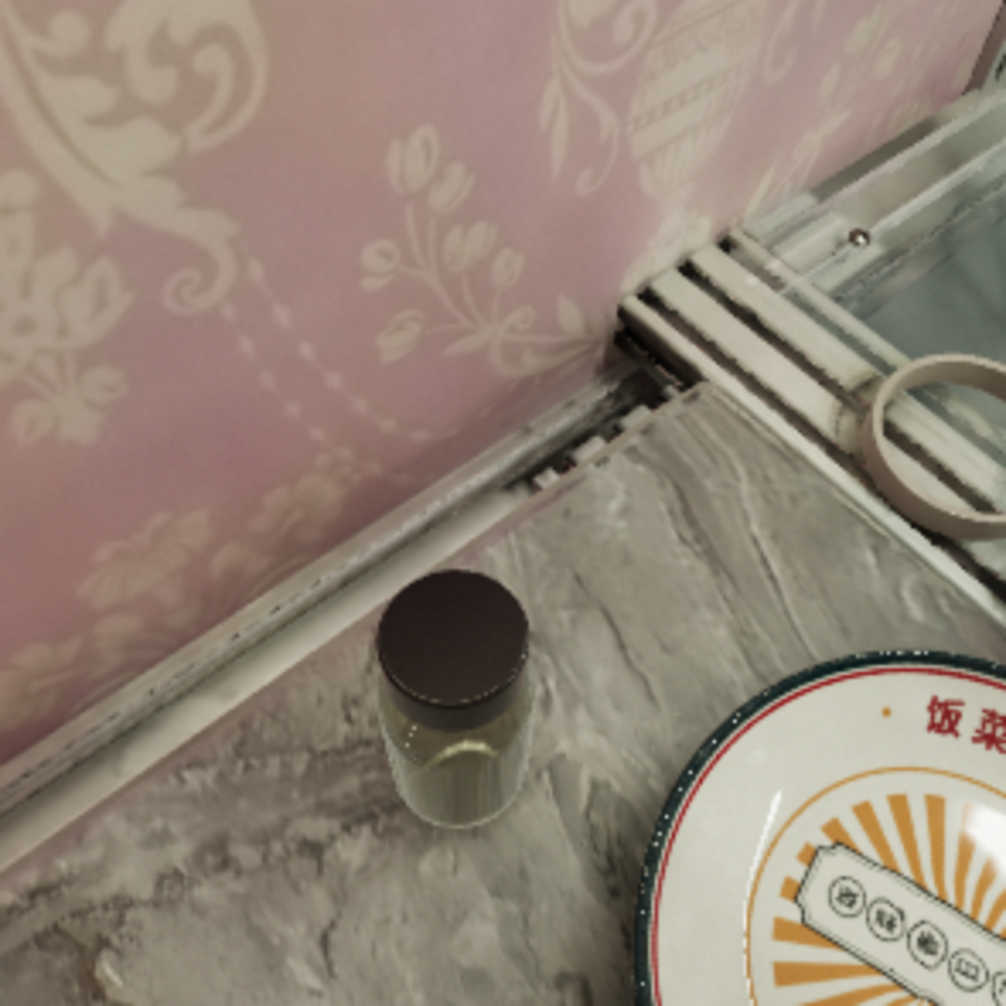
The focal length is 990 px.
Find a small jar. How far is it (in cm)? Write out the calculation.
Position in the image: (489, 762)
Edge pixels: (389, 750), (531, 741)
Apparent span = √((531 − 389)² + (750 − 741)²) = 142 px
Physical span ≈ 4.3 cm
Depth = focal length × physical span ÷ apparent span = 990 × 4.3 ÷ 142 = 30.0 cm
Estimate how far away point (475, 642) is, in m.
0.27
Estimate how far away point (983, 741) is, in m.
0.35
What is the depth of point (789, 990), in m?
0.31
